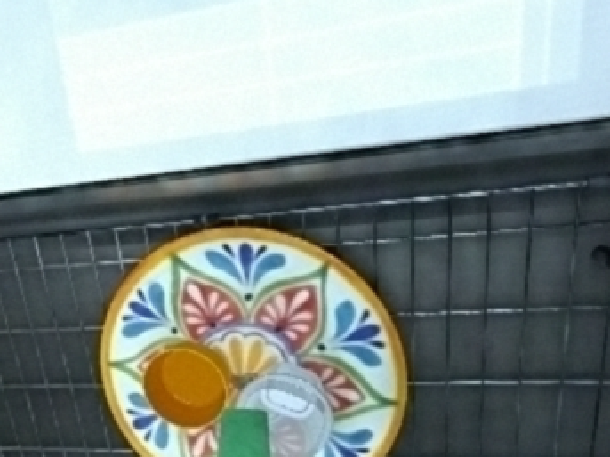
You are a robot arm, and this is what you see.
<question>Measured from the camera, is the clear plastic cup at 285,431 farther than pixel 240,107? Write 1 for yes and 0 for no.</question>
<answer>1</answer>
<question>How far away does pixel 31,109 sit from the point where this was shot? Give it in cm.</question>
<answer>Depth: 17.6 centimeters.</answer>
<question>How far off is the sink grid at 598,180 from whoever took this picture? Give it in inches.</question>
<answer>The sink grid at 598,180 sits about 14.8 inches away.</answer>
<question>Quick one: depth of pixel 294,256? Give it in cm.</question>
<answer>It's about 38.0 centimeters away.</answer>
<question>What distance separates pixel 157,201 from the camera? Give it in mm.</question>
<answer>Roughly 403 millimeters from the viewpoint.</answer>
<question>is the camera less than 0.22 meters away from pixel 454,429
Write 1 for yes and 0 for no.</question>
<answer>0</answer>
